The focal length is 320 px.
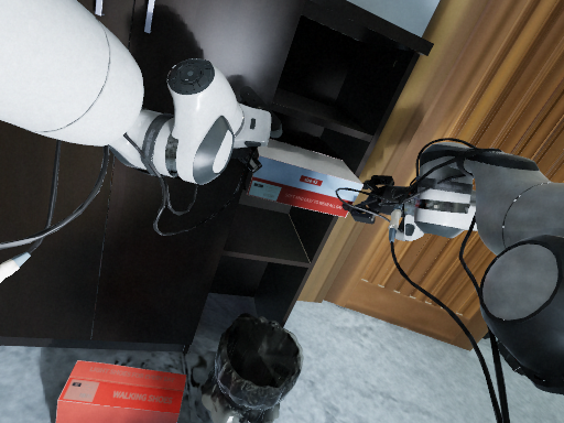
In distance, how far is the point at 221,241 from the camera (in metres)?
0.932

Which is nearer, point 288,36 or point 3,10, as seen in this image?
point 3,10

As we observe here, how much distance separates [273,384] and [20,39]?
1144 mm

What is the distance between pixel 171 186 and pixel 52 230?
21.20 inches

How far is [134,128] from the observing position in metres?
0.485

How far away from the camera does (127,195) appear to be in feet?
2.624

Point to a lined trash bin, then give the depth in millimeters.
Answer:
(256,390), 877 millimeters

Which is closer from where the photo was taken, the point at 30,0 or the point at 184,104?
the point at 30,0

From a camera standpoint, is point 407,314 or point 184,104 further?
point 407,314

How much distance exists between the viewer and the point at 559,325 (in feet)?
0.728

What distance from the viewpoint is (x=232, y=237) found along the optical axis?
105.0 centimetres

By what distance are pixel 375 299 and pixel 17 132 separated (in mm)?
1558

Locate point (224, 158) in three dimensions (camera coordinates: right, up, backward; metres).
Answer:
(-0.093, 0.086, -0.521)

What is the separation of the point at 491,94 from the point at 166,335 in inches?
57.24

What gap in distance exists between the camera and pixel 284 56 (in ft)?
2.337

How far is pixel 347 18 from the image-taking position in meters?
0.694

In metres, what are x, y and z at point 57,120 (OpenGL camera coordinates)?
(-0.171, 0.069, -0.247)

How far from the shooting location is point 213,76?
18.04 inches
